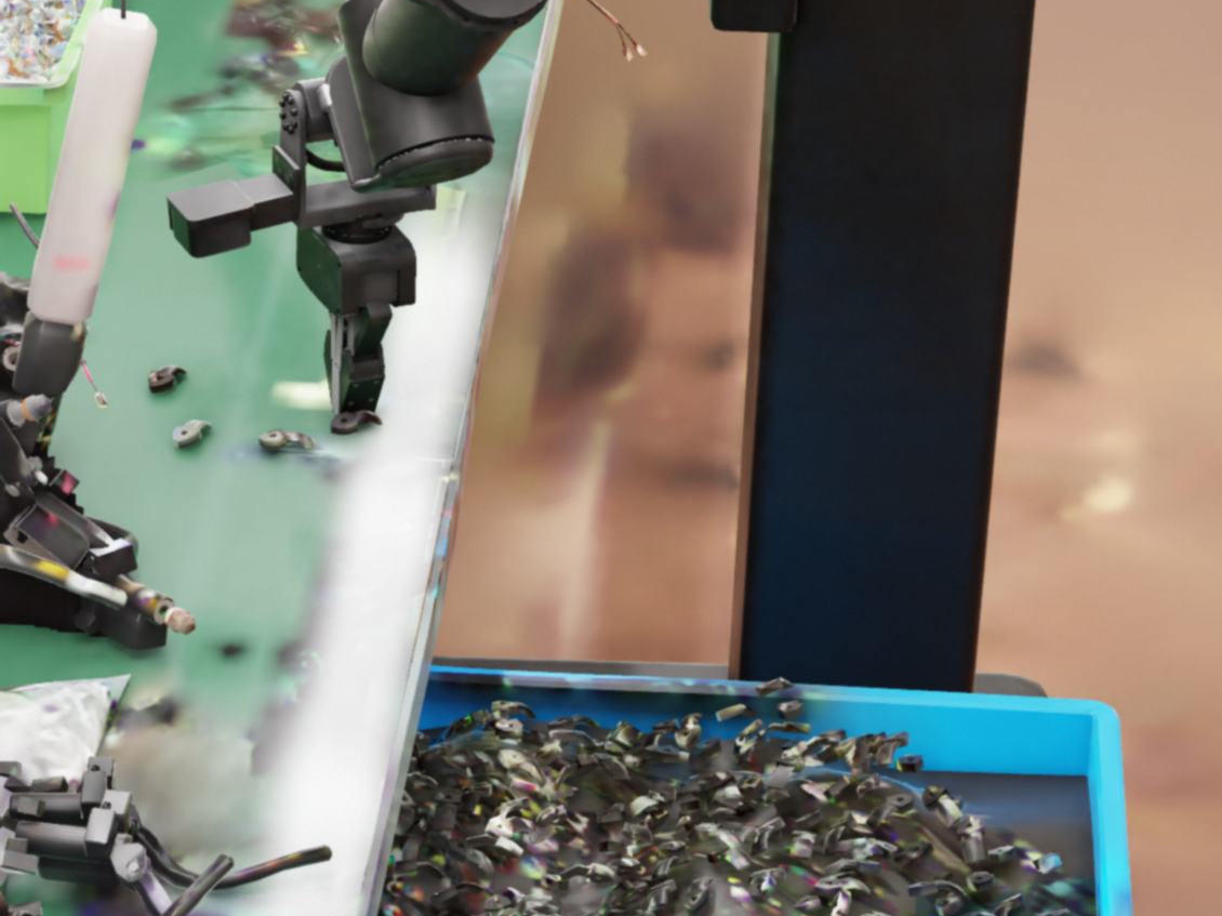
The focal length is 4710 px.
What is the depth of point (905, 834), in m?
3.089
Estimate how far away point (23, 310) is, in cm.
301.5
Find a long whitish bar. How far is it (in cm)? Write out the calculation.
Location: (57, 315)
Opposite edges: (56, 169), (123, 184)
Size in the image = √((123 - 56)² + (184 - 169)²) = 69 px
Real size ≈ 4.1 cm
Distance = focal length × real size / size in the image = 4710 × 4.1 / 69 = 279.9 cm
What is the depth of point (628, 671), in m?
3.915
